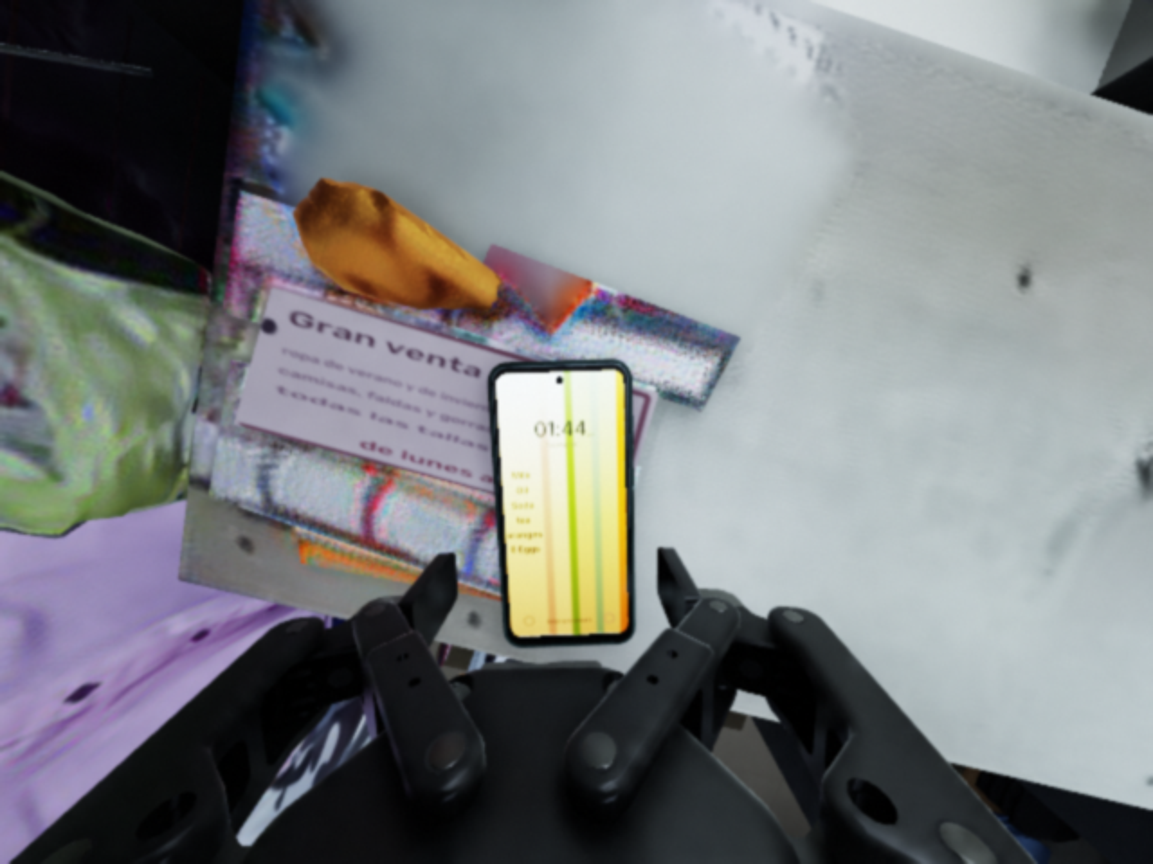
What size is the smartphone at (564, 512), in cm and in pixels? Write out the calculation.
Real size ≈ 17.0 cm
Edges: (559, 360), (569, 645)
Apparent size = √((569 - 559)² + (645 - 360)²) = 285 px
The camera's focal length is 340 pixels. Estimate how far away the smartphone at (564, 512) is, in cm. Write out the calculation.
Distance from the camera = focal length · real size / apparent size = 340 · 17.0 / 285 = 20.3 cm
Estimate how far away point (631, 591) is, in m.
0.200
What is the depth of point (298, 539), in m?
0.208
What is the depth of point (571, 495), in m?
0.192
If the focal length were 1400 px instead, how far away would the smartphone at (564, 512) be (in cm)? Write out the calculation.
Distance from the camera = focal length · real size / apparent size = 1400 · 17.0 / 285 = 83.5 cm
